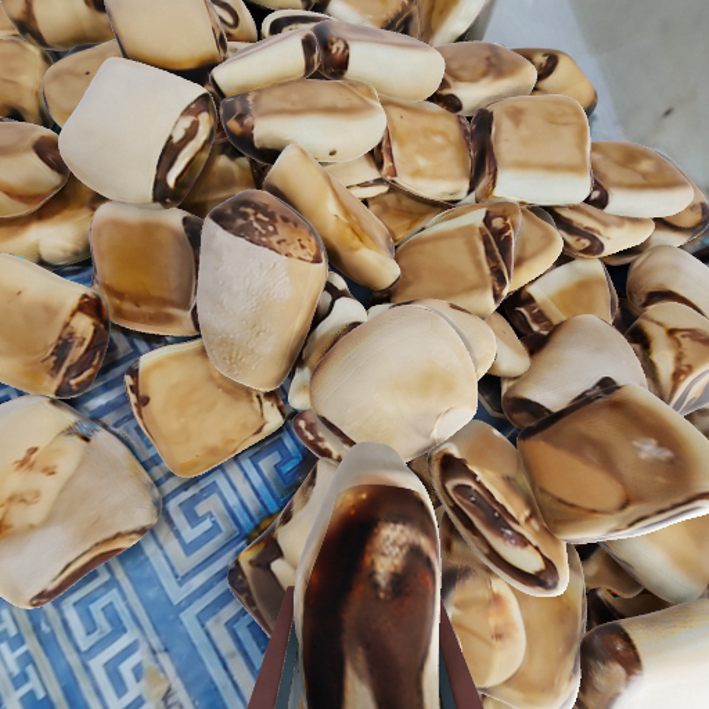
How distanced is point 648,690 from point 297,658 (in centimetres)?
26.2

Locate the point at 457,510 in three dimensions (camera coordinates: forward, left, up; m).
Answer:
(0.209, -0.070, -0.106)

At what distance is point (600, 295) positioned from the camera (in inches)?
12.46

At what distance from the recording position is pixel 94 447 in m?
0.22

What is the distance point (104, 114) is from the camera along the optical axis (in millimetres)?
228

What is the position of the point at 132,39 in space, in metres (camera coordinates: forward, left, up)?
(0.260, 0.188, 0.267)

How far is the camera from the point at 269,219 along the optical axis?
0.20 metres

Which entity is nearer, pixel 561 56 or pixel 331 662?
pixel 331 662

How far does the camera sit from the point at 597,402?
9.39 inches

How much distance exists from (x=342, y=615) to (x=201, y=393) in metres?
0.22

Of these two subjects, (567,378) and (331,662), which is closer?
(331,662)

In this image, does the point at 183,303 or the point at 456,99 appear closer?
the point at 183,303

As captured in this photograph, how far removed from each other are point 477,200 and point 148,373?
345 mm

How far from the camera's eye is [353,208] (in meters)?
0.25

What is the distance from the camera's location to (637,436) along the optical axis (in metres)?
0.21

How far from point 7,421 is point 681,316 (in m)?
0.51

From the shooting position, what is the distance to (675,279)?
301mm
